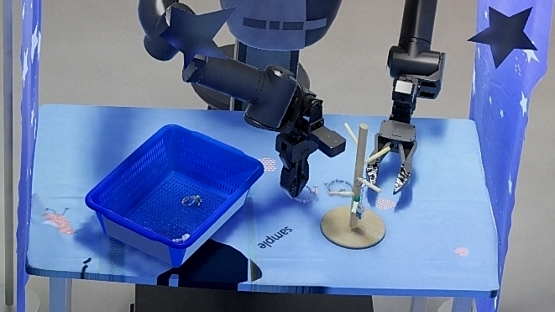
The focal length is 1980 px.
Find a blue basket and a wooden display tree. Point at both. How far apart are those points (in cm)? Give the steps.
Blue basket: at (158, 193), depth ≈ 435.7 cm
Wooden display tree: at (367, 231), depth ≈ 428.9 cm
Offset in the image plane ≈ 46.4 cm
Depth offset = 435.7 - 428.9 = 6.8 cm
Total distance = √(offset in the image plane² + depth offset²) = √(46.4² + 6.8²) = 46.9 cm
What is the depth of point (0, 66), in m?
5.985
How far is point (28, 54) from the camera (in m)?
3.932
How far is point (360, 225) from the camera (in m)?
4.304
